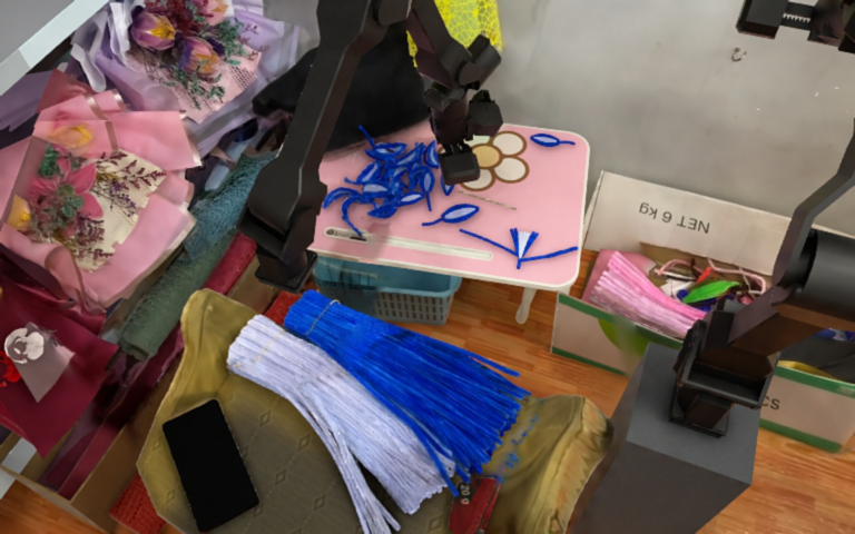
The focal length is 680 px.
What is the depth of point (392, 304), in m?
1.353
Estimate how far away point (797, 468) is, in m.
1.236
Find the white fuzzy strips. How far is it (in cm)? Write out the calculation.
Pixel: (360, 422)
Endpoints: (255, 316), (413, 512)
Size in pixels = sqrt((413 - 255)**2 + (512 - 316)**2) = 252 px
Real size ~ 30.2 cm
Depth = focal length * real size / size in pixels = 680 * 30.2 / 252 = 81.5 cm
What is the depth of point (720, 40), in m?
1.097
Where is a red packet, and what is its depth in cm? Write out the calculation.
Pixel: (467, 515)
Endpoints: (453, 500), (484, 508)
Size in pixels = sqrt((484 - 453)**2 + (508 - 500)**2) = 32 px
Real size ~ 3.6 cm
Depth = focal length * real size / size in pixels = 680 * 3.6 / 32 = 76.5 cm
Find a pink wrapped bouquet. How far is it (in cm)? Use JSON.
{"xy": [108, 158], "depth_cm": 108.1}
